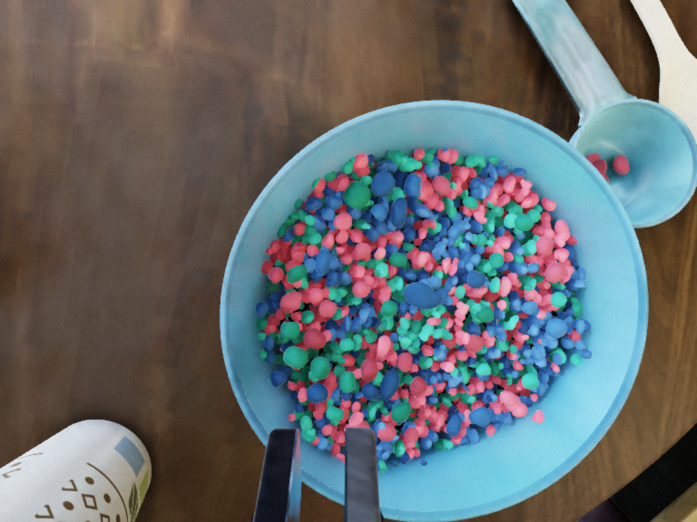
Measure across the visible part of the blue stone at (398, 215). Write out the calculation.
Actual size ≈ 1.3 cm
Opposite edges: (398, 197), (398, 227)
Size in the image = 227 - 197 = 30 px
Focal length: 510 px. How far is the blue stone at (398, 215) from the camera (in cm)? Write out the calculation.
Depth = focal length × actual size / size in the image = 510 × 1.3 / 30 = 22.1 cm
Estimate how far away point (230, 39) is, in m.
0.258
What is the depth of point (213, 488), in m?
0.289
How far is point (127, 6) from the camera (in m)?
0.255
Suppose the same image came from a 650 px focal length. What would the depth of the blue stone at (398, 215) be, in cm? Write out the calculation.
Depth = focal length × actual size / size in the image = 650 × 1.3 / 30 = 28.2 cm
